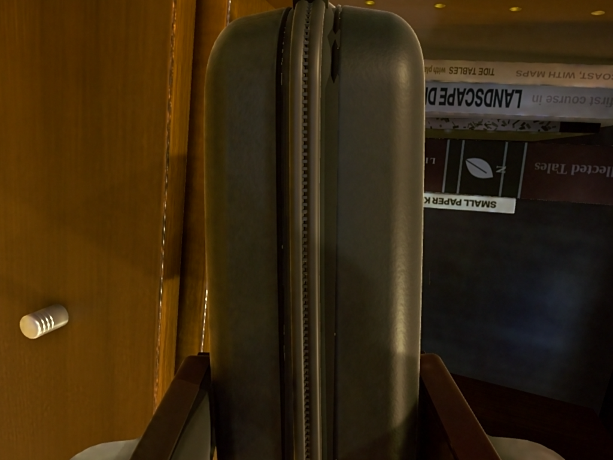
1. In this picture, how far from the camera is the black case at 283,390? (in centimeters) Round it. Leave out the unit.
8
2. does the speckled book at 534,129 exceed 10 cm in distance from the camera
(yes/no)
Yes.
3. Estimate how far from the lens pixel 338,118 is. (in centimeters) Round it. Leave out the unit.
7
